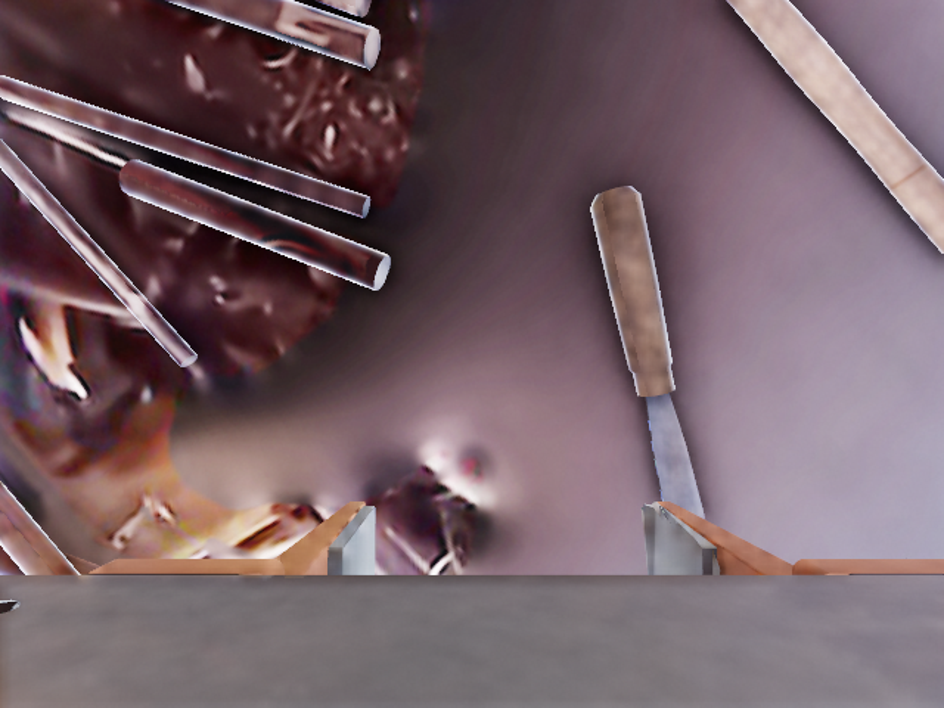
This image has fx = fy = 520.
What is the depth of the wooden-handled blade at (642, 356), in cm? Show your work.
True size ≈ 2.5 cm
Opposite edges: (627, 359), (670, 351)
Size in the image = √((670 − 627)² + (359 − 351)²) = 44 px
Distance = focal length × true size ÷ size in the image = 520 × 2.5 ÷ 44 = 29.5 cm
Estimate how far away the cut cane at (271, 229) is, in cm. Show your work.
True size ≈ 18.6 cm
Opposite edges: (119, 171), (386, 274)
Size in the image = √((386 − 119)² + (274 − 171)²) = 286 px
Distance = focal length × true size ÷ size in the image = 520 × 18.6 ÷ 286 = 33.8 cm
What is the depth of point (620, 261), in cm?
29.4
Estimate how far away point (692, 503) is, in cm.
31.6
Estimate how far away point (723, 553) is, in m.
0.102
